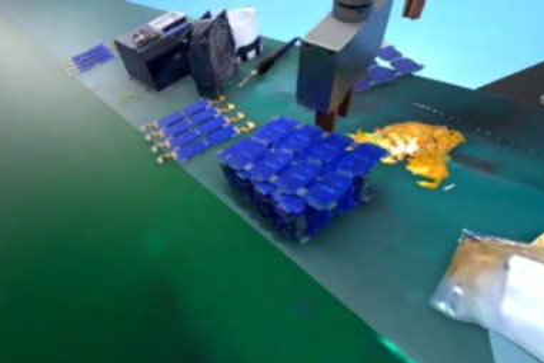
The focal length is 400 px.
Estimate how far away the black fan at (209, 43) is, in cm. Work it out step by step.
Actual size ≈ 14.7 cm
Edges: (203, 14), (219, 92)
Size in pixels = √((219 - 203)² + (92 - 14)²) = 80 px
Distance = focal length × actual size / size in pixels = 400 × 14.7 / 80 = 73.5 cm
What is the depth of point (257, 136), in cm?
54.3
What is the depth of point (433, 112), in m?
0.558
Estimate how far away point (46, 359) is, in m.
0.443
